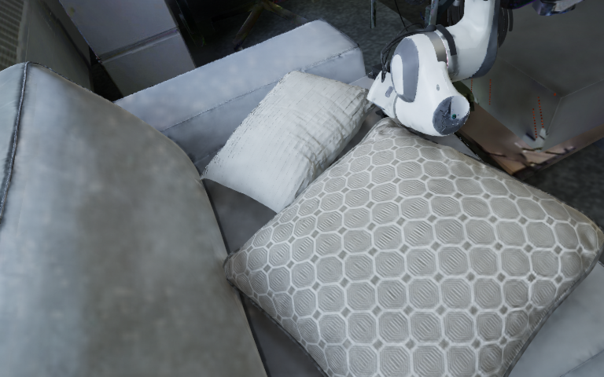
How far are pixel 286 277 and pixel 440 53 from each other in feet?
1.487

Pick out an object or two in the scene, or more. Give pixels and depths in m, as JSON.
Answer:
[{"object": "patterned beige pillow", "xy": [432, 294], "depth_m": 0.567}, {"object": "small white pillow", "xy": [285, 147], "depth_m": 0.843}]

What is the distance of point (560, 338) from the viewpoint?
2.076 feet

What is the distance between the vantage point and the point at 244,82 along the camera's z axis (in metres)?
1.118

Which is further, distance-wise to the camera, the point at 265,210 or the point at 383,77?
the point at 265,210

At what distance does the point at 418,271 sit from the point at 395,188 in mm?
149

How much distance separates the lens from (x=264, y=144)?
858 mm

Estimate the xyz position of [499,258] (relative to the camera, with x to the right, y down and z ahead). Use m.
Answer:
(0.291, 0.104, 0.576)

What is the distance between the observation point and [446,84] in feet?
2.122

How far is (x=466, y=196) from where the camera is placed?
2.076ft

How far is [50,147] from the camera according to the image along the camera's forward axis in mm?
622

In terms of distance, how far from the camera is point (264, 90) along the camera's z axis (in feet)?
3.607

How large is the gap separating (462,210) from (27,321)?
582mm

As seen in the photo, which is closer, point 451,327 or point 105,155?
point 451,327

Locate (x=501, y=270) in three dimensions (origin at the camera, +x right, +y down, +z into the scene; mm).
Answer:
(292, 120, 571)

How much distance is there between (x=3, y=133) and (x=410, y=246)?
0.660 m

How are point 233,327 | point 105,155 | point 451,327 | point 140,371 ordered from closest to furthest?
point 140,371
point 451,327
point 233,327
point 105,155

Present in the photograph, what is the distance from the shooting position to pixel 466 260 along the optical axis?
1.884ft
